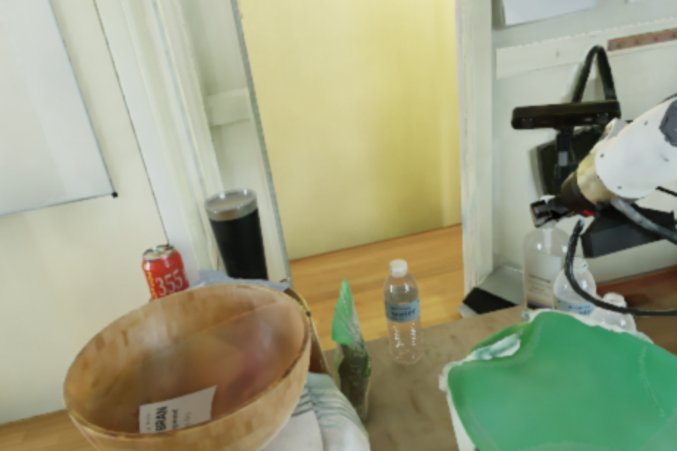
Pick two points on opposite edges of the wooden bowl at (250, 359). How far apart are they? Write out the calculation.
True span: about 25.9 cm
Edge pixels: (85, 436), (309, 324)
Apparent span = sqrt((309 - 85)^2 + (436 - 324)^2) = 250 px
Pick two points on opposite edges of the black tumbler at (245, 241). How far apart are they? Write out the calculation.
True span: about 7.7 cm
Edge pixels: (219, 248), (262, 238)
Apparent span = sqrt((262 - 219)^2 + (248 - 238)^2) = 44 px
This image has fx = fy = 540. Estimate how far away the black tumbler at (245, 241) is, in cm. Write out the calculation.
Depth = focal length * true span / apparent span = 540 * 7.7 / 44 = 94.5 cm
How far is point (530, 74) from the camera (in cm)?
209.9
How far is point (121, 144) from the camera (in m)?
1.927
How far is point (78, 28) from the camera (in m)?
1.751
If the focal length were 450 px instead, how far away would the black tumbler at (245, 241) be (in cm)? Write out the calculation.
Depth = focal length * true span / apparent span = 450 * 7.7 / 44 = 78.8 cm
